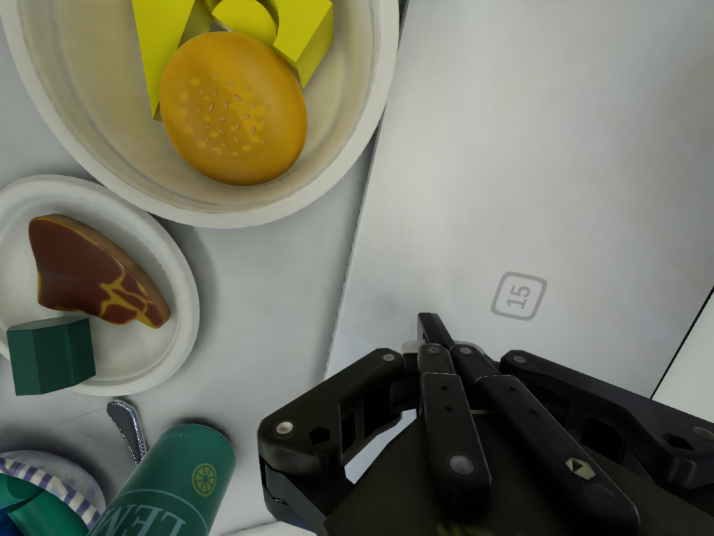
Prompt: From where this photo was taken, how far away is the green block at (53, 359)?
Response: The depth of the green block at (53, 359) is 191 mm.

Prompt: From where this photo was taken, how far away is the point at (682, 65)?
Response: The depth of the point at (682, 65) is 161 mm.

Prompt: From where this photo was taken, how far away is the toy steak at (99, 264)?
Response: The depth of the toy steak at (99, 264) is 195 mm.

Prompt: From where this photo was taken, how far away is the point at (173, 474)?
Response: The depth of the point at (173, 474) is 203 mm.

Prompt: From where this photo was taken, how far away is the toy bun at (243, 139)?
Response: The depth of the toy bun at (243, 139) is 150 mm.

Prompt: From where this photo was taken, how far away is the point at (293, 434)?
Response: The depth of the point at (293, 434) is 83 mm.

